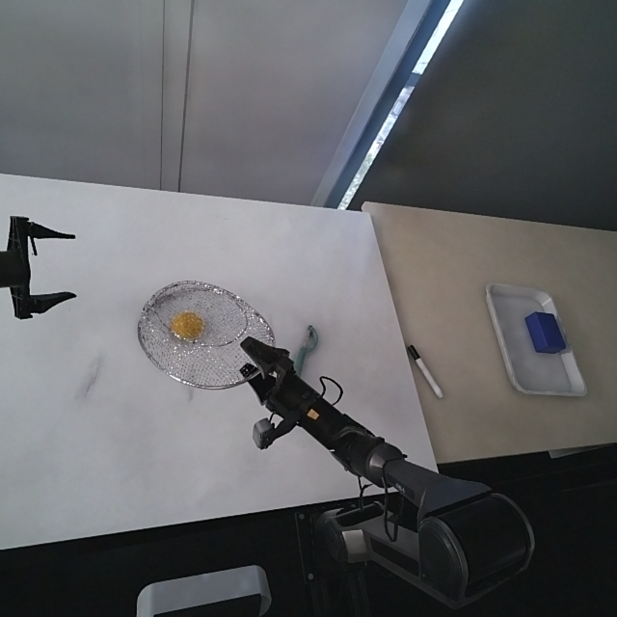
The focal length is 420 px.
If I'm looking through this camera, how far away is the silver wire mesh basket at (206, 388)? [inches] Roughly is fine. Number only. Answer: 28
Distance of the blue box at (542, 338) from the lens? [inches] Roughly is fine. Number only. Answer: 46
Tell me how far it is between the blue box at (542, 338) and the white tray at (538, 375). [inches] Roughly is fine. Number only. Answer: 4
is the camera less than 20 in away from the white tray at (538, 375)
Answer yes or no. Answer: No.
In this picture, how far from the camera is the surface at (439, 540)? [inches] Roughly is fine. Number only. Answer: 15
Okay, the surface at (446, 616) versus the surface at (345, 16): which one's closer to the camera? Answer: surface at (345, 16)
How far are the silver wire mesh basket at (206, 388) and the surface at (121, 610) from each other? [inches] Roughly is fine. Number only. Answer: 14
